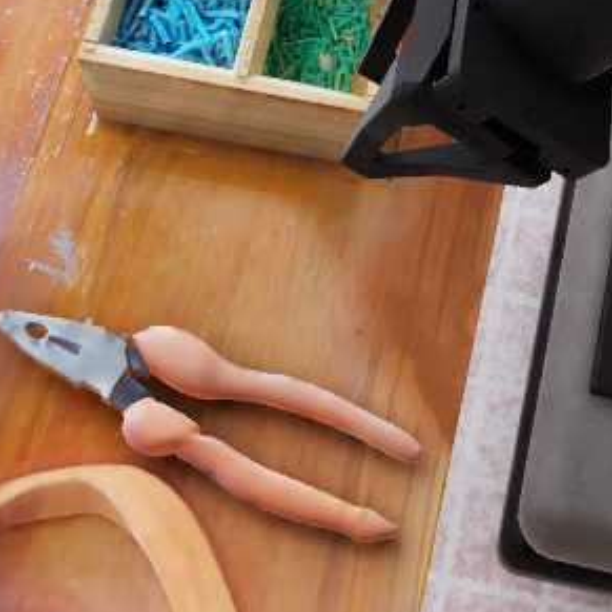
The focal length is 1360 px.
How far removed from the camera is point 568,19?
40.3 centimetres

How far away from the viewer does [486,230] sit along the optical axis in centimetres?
64.3

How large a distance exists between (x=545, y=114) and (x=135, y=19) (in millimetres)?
277

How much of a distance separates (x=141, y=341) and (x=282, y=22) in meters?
0.172

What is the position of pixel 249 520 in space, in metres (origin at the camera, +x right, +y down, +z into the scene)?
(-0.024, 0.092, 0.602)

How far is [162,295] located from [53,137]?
0.099 m

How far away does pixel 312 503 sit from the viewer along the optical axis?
0.586 m

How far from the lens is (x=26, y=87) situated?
2.206 feet

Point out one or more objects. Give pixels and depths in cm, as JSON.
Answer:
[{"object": "pliers", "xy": [194, 375], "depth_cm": 59.8}]

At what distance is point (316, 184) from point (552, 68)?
0.794 feet

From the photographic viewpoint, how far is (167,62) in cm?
61.0

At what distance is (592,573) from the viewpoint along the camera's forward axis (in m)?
1.233

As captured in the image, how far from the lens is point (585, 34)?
15.96 inches

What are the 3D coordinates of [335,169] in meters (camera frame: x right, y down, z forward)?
(0.014, -0.066, 0.655)

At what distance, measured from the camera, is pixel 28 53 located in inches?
26.71
